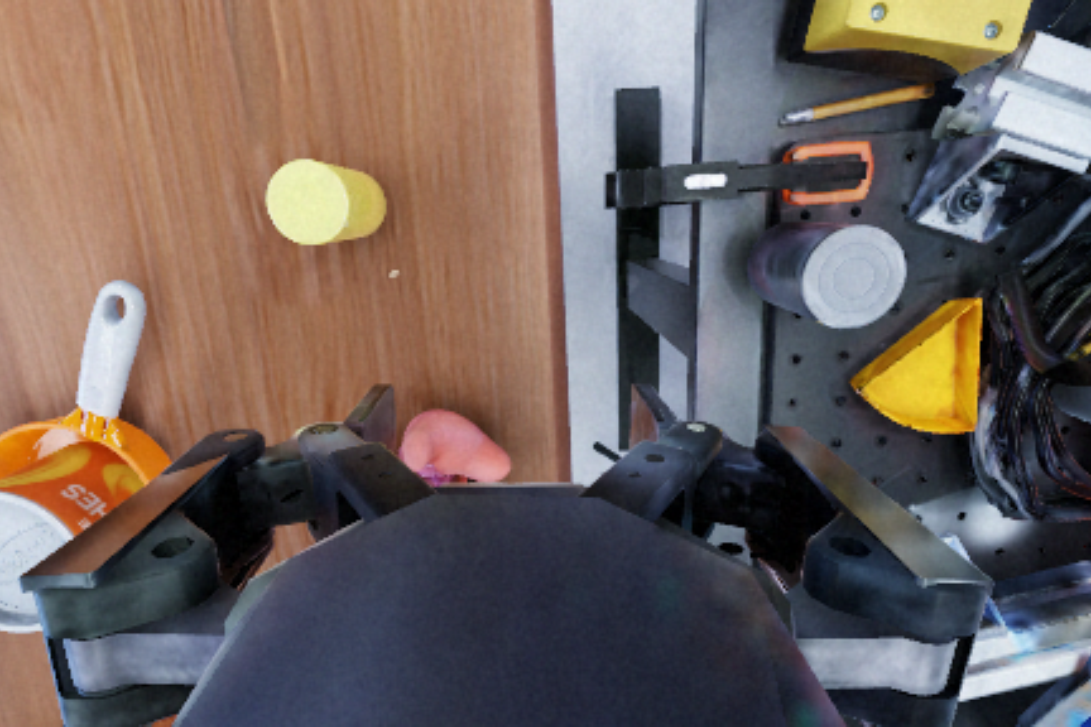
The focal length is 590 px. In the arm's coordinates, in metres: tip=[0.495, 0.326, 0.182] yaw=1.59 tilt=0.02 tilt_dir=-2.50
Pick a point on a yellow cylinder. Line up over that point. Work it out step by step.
Yellow cylinder: at (327, 208)
Going straight down, the gripper lands at: (515, 347)
Error right in the image ≈ -0.066 m
Error up in the image ≈ 0.065 m
Image right, in the arm's axes = (cos(yaw), sin(yaw)) = (cos(1.59), sin(1.59)) = (-0.019, 1.000)
Image up, in the arm's axes = (-sin(yaw), cos(yaw)) = (-1.000, -0.019)
Move = error right × image right + error up × image up = -0.066 × (-0.019, 1.000) + 0.065 × (-1.000, -0.019) = (-0.064, -0.067) m
Goal = tip + move = (0.495, 0.326) + (-0.064, -0.067) = (0.431, 0.259) m
Distance to move = √((-0.064)² + (-0.067)²) = 0.093 m
Lined up to begin with (within 0.02 m)? 0.093 ≥ 0.02, so no
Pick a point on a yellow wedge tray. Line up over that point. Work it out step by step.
Yellow wedge tray: at (945, 390)
Going straight down, the gripper lands at: (515, 347)
Error right in the image ≈ 0.231 m
Error up in the image ≈ -0.030 m
Image right, in the arm's axes = (cos(yaw), sin(yaw)) = (cos(1.59), sin(1.59)) = (-0.019, 1.000)
Image up, in the arm's axes = (-sin(yaw), cos(yaw)) = (-1.000, -0.019)
Move = error right × image right + error up × image up = 0.231 × (-0.019, 1.000) + (-0.030) × (-1.000, -0.019) = (0.026, 0.232) m
Goal = tip + move = (0.495, 0.326) + (0.026, 0.232) = (0.521, 0.558) m
Distance to move = √(0.026² + 0.232²) = 0.233 m
Lined up to begin with (within 0.02 m)? 0.233 ≥ 0.02, so no
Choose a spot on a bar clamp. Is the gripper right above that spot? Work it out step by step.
Bar clamp: at (839, 183)
Going straight down, the gripper lands at: (515, 347)
Error right in the image ≈ 0.158 m
Error up in the image ≈ 0.077 m
Image right, in the arm's axes = (cos(yaw), sin(yaw)) = (cos(1.59), sin(1.59)) = (-0.019, 1.000)
Image up, in the arm's axes = (-sin(yaw), cos(yaw)) = (-1.000, -0.019)
Move = error right × image right + error up × image up = 0.158 × (-0.019, 1.000) + 0.077 × (-1.000, -0.019) = (-0.080, 0.157) m
Goal = tip + move = (0.495, 0.326) + (-0.080, 0.157) = (0.415, 0.483) m
Distance to move = √((-0.080)² + 0.157²) = 0.176 m
Lined up (within 0.02 m)? 0.176 ≥ 0.02, so no
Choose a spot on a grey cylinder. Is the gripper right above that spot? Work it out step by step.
Grey cylinder: at (806, 266)
Going straight down, the gripper lands at: (515, 347)
Error right in the image ≈ 0.122 m
Error up in the image ≈ 0.042 m
Image right, in the arm's axes = (cos(yaw), sin(yaw)) = (cos(1.59), sin(1.59)) = (-0.019, 1.000)
Image up, in the arm's axes = (-sin(yaw), cos(yaw)) = (-1.000, -0.019)
Move = error right × image right + error up × image up = 0.122 × (-0.019, 1.000) + 0.042 × (-1.000, -0.019) = (-0.044, 0.121) m
Goal = tip + move = (0.495, 0.326) + (-0.044, 0.121) = (0.451, 0.447) m
Distance to move = √((-0.044)² + 0.121²) = 0.129 m
Lined up (within 0.02 m)? 0.129 ≥ 0.02, so no
